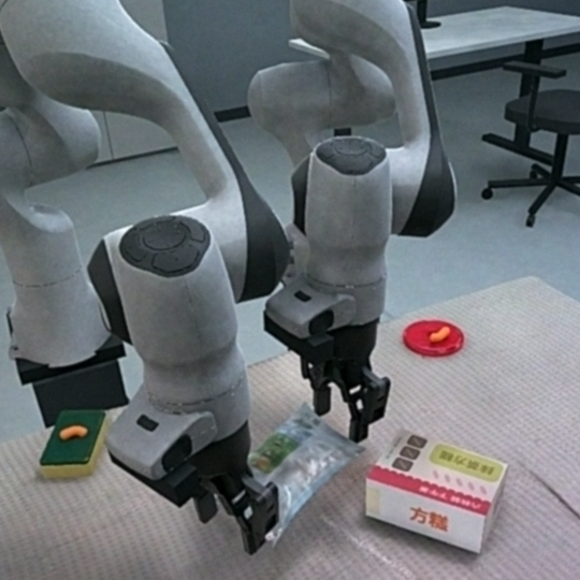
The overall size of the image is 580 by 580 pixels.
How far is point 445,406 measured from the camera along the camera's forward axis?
0.991 metres

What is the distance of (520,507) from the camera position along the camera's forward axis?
822 millimetres

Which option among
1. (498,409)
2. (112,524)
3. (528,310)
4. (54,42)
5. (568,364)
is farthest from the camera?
(528,310)

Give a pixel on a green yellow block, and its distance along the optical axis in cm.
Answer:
(67, 451), 90.6 cm

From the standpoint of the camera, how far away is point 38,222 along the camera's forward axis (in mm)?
998

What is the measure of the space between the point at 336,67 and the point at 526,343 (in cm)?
53.4

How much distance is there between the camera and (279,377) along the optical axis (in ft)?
3.516

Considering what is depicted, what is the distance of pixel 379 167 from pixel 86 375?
2.207ft

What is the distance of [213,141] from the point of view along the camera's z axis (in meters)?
0.635

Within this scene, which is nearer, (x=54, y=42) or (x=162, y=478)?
(x=162, y=478)

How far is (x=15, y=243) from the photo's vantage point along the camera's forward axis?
3.291 feet

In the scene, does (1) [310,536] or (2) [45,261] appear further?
(2) [45,261]

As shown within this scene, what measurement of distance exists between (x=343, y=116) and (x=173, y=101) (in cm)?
54.8

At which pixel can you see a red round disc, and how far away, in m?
(419, 331), 1.146 m

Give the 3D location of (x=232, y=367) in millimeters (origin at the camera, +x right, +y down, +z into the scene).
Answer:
(-47, 64, 562)

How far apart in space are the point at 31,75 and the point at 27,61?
14 mm

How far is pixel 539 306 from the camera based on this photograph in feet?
3.980

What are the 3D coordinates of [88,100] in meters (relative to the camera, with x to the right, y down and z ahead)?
(-0.184, -0.173, 0.636)

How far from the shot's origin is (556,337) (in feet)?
3.699
